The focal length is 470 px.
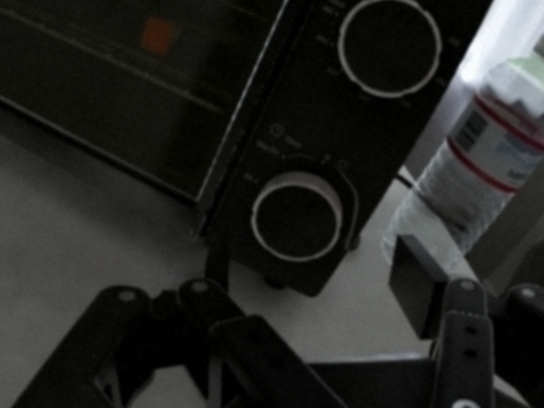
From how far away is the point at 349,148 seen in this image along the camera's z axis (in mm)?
210

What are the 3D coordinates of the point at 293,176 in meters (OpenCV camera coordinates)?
(0.009, -0.012, 0.207)

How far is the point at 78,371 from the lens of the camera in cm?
8.2

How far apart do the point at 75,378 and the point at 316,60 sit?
160 mm

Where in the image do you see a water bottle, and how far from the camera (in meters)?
(502, 134), 0.259 meters

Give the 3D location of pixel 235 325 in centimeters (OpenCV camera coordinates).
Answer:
(-0.7, 2.6, 9.6)

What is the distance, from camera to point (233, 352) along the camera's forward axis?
0.291 feet

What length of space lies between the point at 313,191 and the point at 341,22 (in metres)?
0.074

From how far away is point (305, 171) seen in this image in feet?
0.716

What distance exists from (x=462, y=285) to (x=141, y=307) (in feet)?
0.285

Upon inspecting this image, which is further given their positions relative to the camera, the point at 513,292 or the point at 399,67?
the point at 399,67

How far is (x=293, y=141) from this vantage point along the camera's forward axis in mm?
213

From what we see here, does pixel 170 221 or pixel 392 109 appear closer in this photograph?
pixel 392 109

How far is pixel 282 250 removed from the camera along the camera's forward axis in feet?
0.716

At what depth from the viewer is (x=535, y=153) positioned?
259 mm

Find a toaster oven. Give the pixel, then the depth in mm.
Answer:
(257, 74), 197 mm

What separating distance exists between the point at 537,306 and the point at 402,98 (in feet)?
0.368

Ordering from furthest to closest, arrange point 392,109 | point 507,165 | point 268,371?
point 507,165, point 392,109, point 268,371

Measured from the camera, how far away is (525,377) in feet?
0.387
